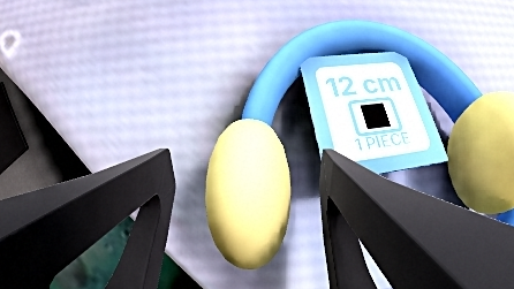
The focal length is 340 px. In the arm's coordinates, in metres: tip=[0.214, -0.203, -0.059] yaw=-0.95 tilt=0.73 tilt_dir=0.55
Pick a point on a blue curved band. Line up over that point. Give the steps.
Blue curved band: pixel (345, 71)
Going straight down, the gripper lands at: (246, 171)
Offset right in the picture: about 0.034 m
Offset up in the picture: about 0.034 m
Picture right, in the arm's axes = (cos(yaw), sin(yaw)) = (cos(-0.95), sin(-0.95)) = (0.582, -0.813)
Picture up, in the arm's axes = (-sin(yaw), cos(yaw)) = (0.813, 0.582)
Move = offset right * picture right + offset up * picture up = 0.034 * (0.582, -0.813) + 0.034 * (0.813, 0.582) = (0.047, -0.008) m
Goal = tip + move = (0.214, -0.203) + (0.047, -0.008) = (0.261, -0.211) m
Distance to move = sqrt(0.047^2 + (-0.008)^2) = 0.048 m
Lined up to begin with (within 0.02 m)? 0.048 >= 0.02, so no
